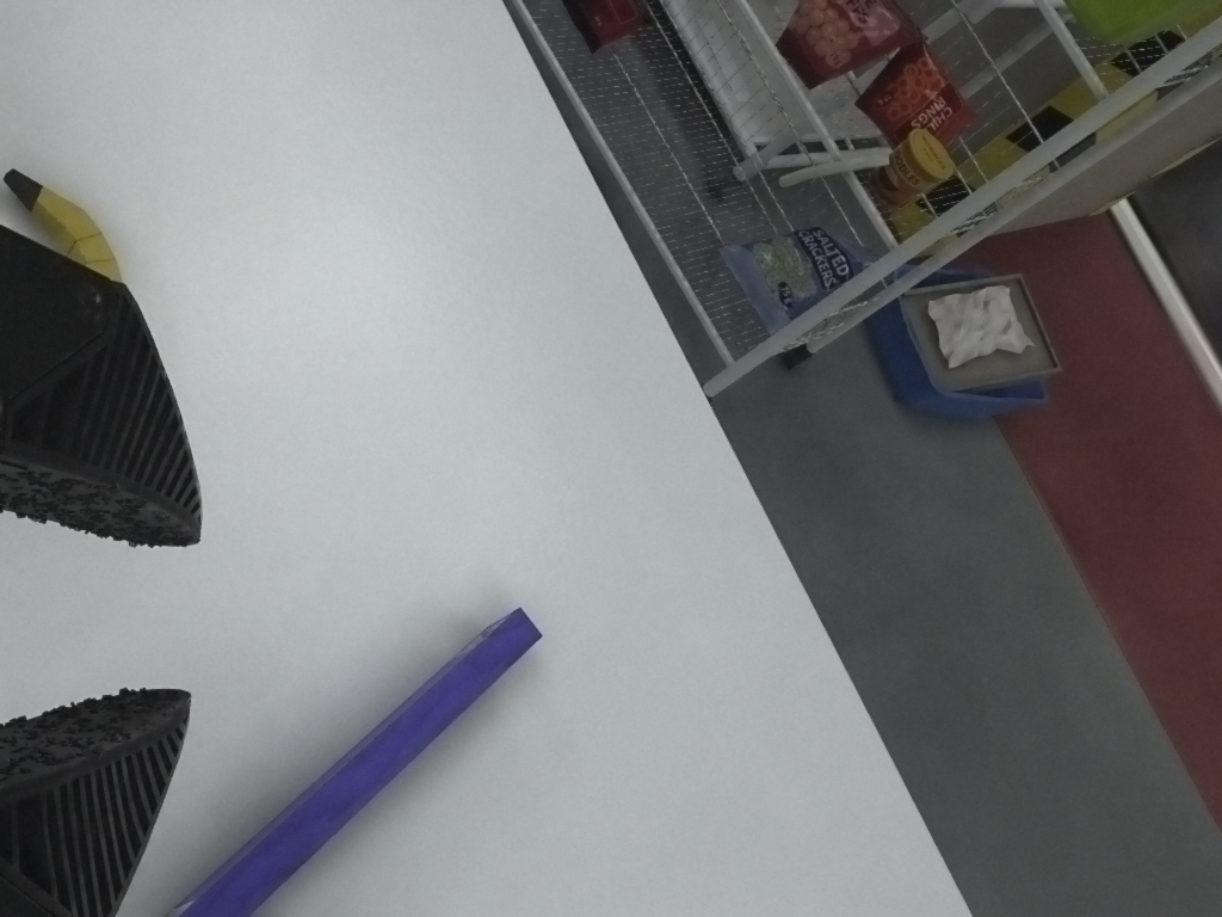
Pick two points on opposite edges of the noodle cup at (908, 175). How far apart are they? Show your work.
Real size ≈ 9.2 cm
Endpoints: (882, 202), (940, 144)
Apparent size = √((940 − 882)² + (202 − 144)²) = 82 px
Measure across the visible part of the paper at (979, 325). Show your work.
Real size ≈ 10.3 cm
Endpoints: (972, 291), (986, 354)
Apparent size = √((986 − 972)² + (354 − 291)²) = 65 px
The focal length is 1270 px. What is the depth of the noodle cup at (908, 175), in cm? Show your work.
Depth = focal length × real size ÷ apparent size = 1270 × 9.2 ÷ 82 = 142.5 cm
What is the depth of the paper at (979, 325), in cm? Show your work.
Depth = focal length × real size ÷ apparent size = 1270 × 10.3 ÷ 65 = 201.2 cm
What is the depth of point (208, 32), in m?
0.384
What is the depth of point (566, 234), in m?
0.442
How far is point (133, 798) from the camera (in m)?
0.171
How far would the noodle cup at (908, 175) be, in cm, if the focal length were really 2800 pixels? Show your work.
Depth = focal length × real size ÷ apparent size = 2800 × 9.2 ÷ 82 = 314.1 cm
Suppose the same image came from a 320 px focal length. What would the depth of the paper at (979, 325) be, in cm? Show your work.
Depth = focal length × real size ÷ apparent size = 320 × 10.3 ÷ 65 = 50.7 cm
